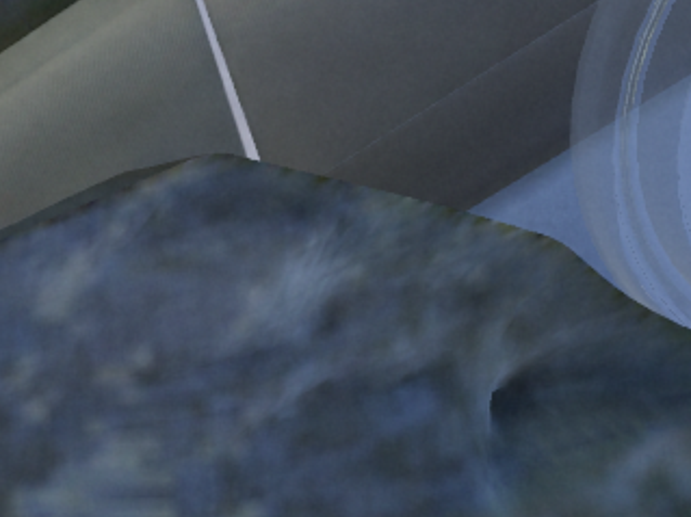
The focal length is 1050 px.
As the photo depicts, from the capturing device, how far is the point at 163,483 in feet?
0.209

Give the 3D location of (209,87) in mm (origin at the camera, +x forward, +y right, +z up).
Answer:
(363, -48, 60)

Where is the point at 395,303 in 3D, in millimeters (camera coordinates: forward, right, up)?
(57, 3, -2)

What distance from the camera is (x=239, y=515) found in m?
0.064

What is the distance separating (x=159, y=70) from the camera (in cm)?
43.0

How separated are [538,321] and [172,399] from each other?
0.068 feet

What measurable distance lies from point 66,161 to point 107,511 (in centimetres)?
34.0

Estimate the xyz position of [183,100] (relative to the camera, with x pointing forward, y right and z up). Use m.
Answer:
(0.368, -0.058, 0.056)

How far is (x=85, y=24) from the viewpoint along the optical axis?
0.665 meters

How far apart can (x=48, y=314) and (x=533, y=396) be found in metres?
0.029

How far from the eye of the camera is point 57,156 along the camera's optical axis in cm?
40.4

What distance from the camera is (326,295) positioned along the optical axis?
0.057 metres

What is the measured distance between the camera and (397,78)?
0.882 ft

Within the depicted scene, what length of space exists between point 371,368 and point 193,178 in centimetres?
1.5

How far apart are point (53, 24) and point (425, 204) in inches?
30.10

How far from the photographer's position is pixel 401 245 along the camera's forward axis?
55mm

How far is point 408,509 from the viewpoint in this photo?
6.1 centimetres
